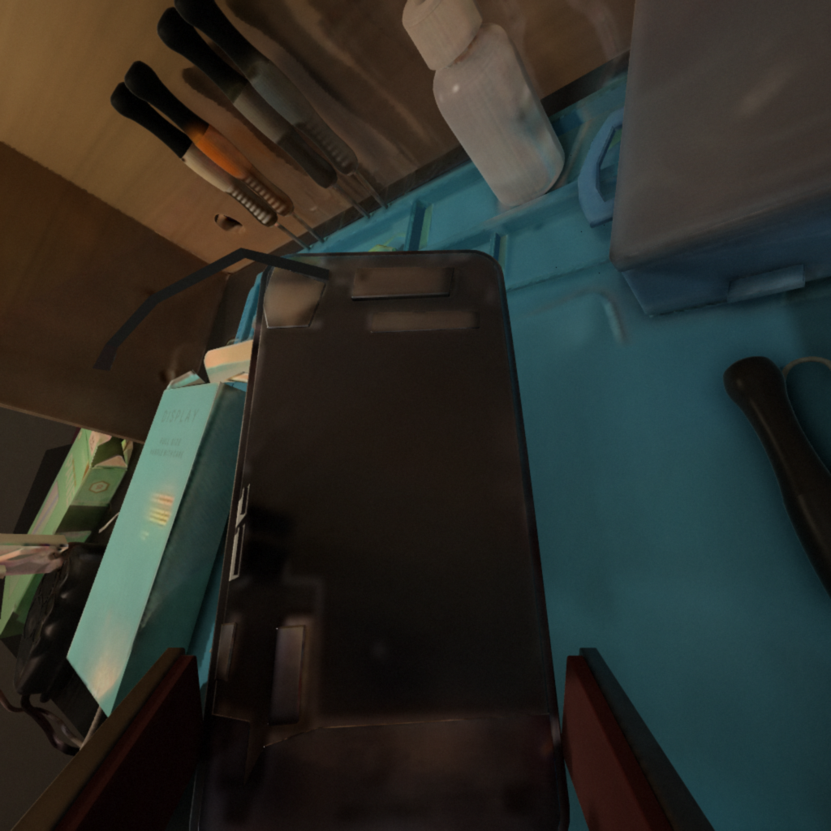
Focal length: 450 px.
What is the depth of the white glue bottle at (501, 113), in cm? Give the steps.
True size ≈ 3.7 cm
Opposite edges: (455, 135), (538, 97)
Size in the image = √((538 - 455)² + (135 - 97)²) = 91 px
Depth = focal length · true size / size in the image = 450 · 3.7 / 91 = 18.3 cm
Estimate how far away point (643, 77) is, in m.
0.150
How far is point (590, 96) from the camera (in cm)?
20.8
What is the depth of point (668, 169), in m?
0.136
